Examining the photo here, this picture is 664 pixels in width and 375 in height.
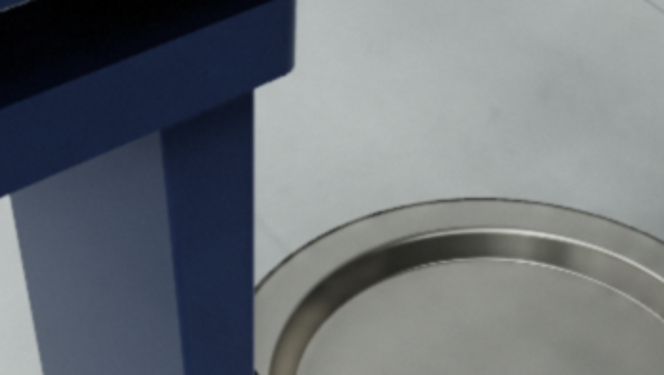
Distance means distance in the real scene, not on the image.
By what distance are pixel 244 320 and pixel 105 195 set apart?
0.047ft

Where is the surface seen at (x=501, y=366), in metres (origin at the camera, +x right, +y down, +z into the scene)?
(0.021, 0.022, 0.198)

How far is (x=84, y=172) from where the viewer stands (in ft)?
0.394

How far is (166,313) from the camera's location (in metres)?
0.119

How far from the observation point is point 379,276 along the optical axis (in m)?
0.209

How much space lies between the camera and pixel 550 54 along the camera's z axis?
0.280 meters

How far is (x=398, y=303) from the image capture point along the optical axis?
0.206 meters

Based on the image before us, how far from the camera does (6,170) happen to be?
91mm

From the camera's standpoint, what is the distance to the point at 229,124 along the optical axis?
0.109 metres

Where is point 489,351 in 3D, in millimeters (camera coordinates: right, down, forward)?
(20, 20, 200)

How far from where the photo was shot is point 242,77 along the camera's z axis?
100mm

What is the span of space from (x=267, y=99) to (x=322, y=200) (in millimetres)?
28

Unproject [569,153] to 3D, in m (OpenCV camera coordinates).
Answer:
(0.038, -0.005, 0.258)

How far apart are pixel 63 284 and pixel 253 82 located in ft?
0.136

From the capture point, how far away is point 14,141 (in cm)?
9.0
